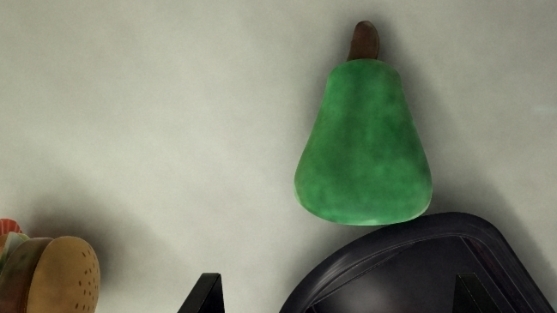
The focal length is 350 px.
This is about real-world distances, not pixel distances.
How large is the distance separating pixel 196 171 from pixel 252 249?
62 mm

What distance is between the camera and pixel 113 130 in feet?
0.752

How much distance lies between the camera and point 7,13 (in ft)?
0.717

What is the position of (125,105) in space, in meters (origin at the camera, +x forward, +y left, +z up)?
(0.223, 0.086, 0.029)

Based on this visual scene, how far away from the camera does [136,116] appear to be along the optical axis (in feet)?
0.733

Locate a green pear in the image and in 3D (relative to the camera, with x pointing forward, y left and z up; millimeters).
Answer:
[368, 137], at (148, -40, 8)

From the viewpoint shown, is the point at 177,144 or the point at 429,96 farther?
the point at 177,144

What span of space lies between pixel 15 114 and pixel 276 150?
157 mm

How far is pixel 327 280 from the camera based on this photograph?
197mm

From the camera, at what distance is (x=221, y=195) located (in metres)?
0.230

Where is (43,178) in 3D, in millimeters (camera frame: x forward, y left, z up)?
(250, 145, -15)

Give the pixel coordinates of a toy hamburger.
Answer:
(1, 267)

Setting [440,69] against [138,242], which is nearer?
[440,69]

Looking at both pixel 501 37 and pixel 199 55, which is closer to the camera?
pixel 501 37

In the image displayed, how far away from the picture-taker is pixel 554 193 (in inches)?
7.35

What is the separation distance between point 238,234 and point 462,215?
139 mm

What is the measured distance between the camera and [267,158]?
21.6 centimetres

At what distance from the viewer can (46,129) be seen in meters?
0.237

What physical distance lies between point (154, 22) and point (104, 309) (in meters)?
0.207
